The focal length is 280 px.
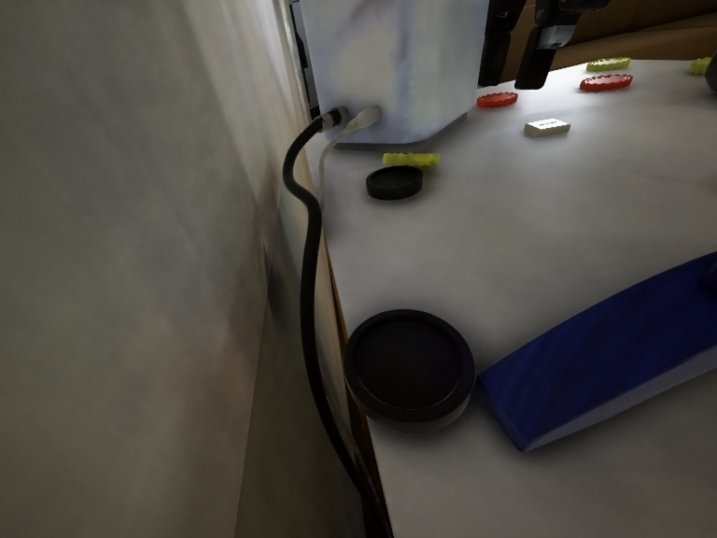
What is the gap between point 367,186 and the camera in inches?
6.19

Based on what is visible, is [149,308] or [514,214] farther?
[514,214]

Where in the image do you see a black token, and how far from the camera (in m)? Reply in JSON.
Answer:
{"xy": [403, 363], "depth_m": 0.072}

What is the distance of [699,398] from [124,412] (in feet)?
0.399

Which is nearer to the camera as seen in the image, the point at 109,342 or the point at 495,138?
the point at 109,342

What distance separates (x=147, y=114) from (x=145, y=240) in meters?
0.045

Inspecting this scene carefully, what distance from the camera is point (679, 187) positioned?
0.128 metres

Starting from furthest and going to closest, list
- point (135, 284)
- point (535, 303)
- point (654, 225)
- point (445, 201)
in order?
point (445, 201)
point (654, 225)
point (535, 303)
point (135, 284)

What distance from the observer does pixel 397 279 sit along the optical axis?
10.5 centimetres

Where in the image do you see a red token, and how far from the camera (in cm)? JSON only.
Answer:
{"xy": [597, 84], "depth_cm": 24.8}

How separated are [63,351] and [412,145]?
0.673 feet

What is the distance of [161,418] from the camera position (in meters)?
0.066

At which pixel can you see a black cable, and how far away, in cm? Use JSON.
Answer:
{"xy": [295, 149], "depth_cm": 17.9}

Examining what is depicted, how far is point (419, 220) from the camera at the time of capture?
5.28 inches

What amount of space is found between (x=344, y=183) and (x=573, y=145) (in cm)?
13.4

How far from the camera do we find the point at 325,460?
269mm

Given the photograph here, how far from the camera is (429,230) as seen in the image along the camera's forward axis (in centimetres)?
12.7

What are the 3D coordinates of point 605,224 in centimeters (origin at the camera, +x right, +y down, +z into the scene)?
(9.1, -1.7, 11.5)

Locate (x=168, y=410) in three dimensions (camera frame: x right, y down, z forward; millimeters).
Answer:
(-51, 37, 69)

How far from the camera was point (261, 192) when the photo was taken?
0.222 metres
